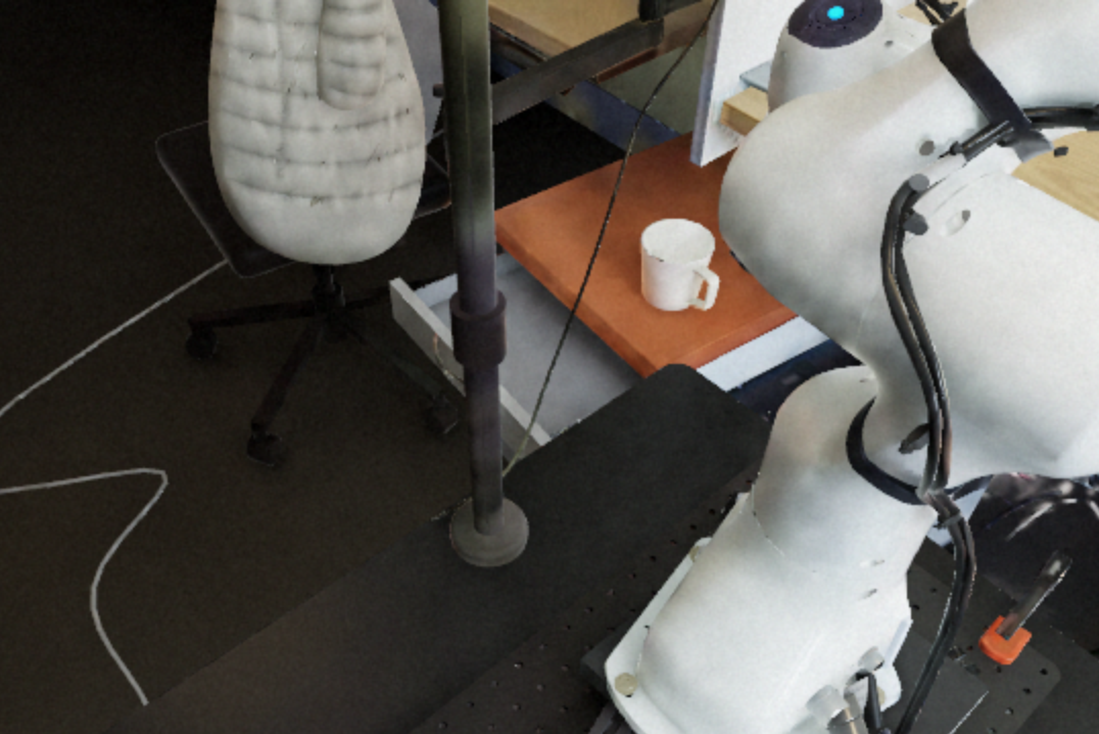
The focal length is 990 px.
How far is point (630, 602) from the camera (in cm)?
81.1
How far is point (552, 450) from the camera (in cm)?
93.0
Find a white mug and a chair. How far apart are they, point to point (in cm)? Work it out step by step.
White mug: at (681, 270), depth: about 125.4 cm
Chair: at (356, 160), depth: about 130.6 cm
Difference in the image plane: about 45.1 cm
Depth difference = 130.6 - 125.4 = 5.2 cm
Distance = sqrt(difference in the image plane^2 + depth difference^2) = sqrt(45.1^2 + 5.2^2) = 45.4 cm
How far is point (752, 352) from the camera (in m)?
1.371
